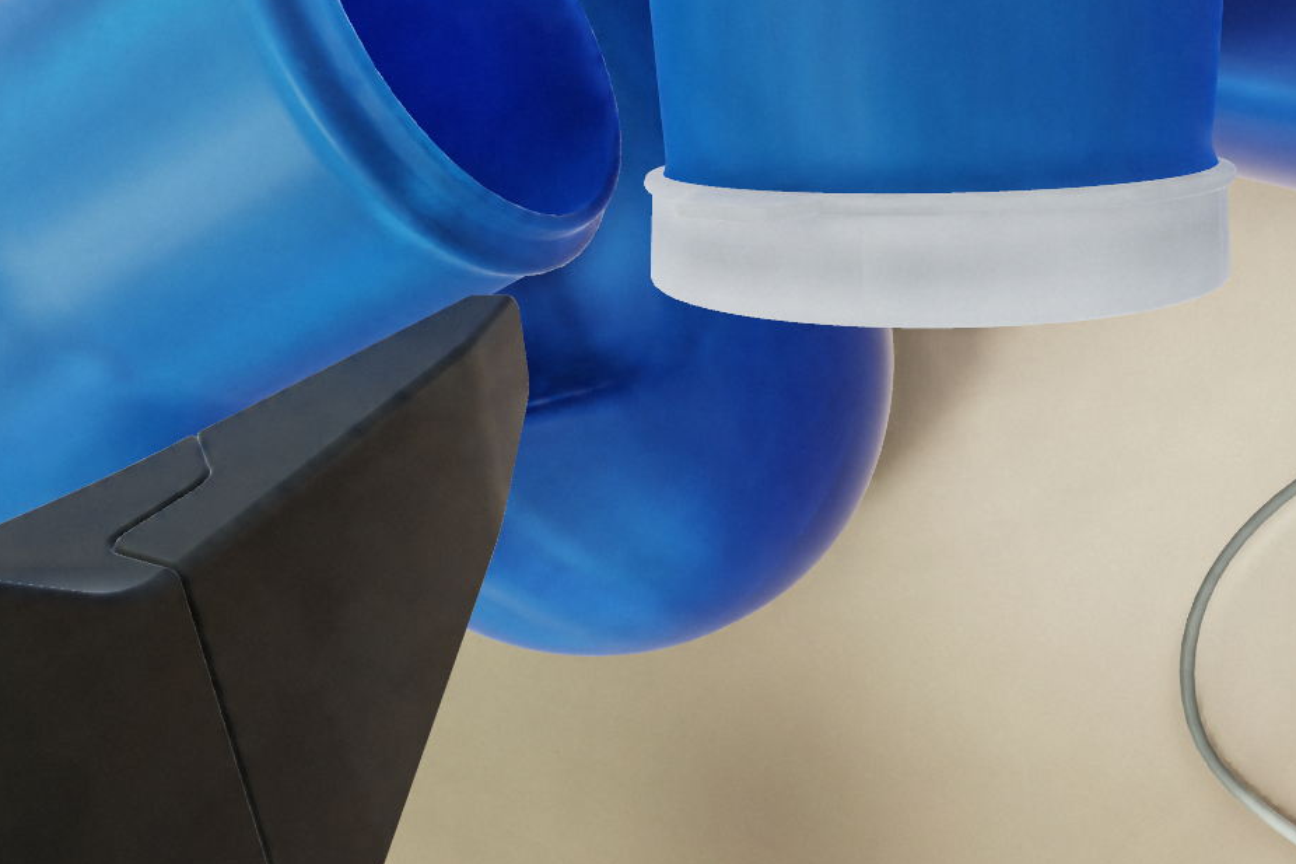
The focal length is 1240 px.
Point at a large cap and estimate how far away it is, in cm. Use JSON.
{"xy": [1130, 242], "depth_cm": 10.7}
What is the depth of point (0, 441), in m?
0.136
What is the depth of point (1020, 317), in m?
0.105
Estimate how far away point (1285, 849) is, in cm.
29.7
